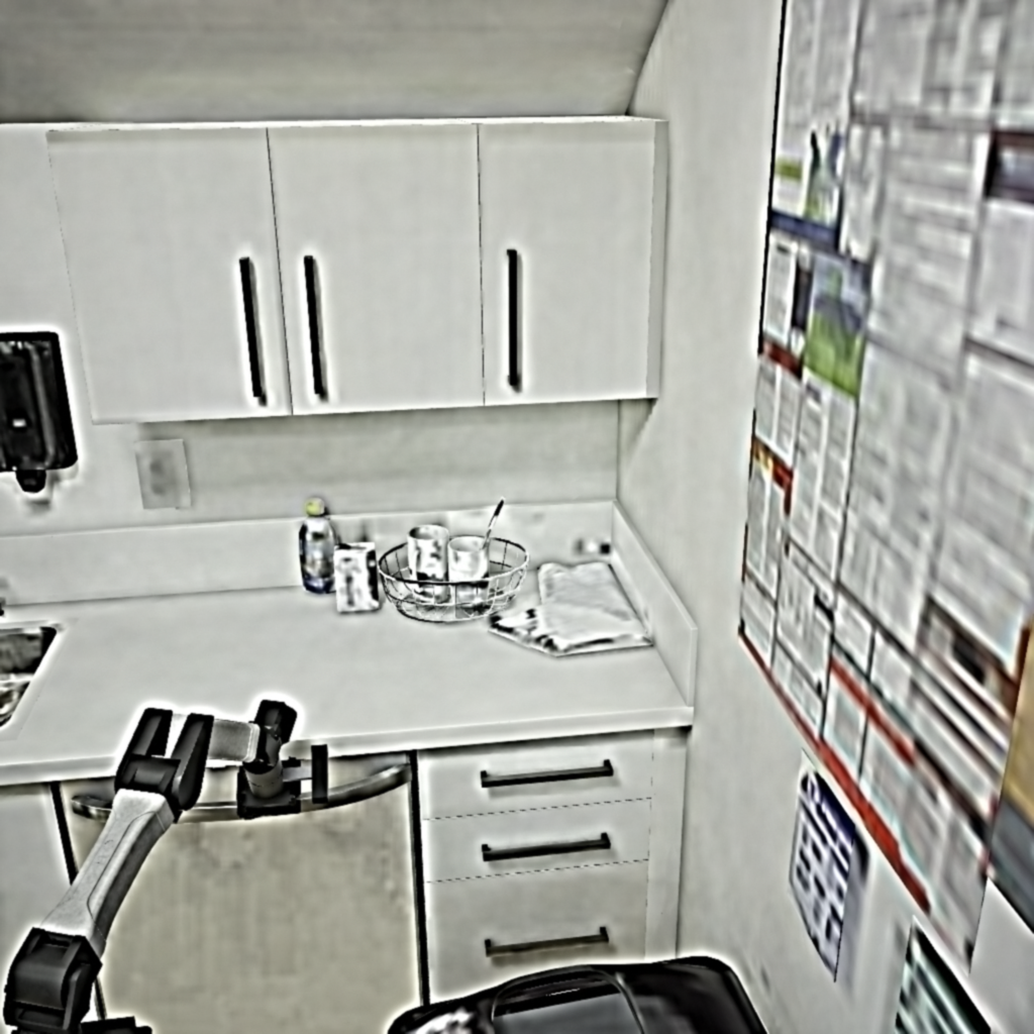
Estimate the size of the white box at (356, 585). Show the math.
Real span ≈ 14.3 cm
Opposite edges: (353, 543), (358, 610)
Span in pixels = √((358 − 353)² + (610 − 543)²) = 67 px
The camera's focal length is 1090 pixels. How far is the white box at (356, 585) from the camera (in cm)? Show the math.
Depth = focal length × real span / span in pixels = 1090 × 14.3 / 67 = 232.6 cm
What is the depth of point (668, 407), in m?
1.977
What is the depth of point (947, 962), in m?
1.078
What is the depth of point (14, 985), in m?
1.180
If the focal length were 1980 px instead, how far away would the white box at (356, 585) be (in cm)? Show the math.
Depth = focal length × real span / span in pixels = 1980 × 14.3 / 67 = 422.6 cm
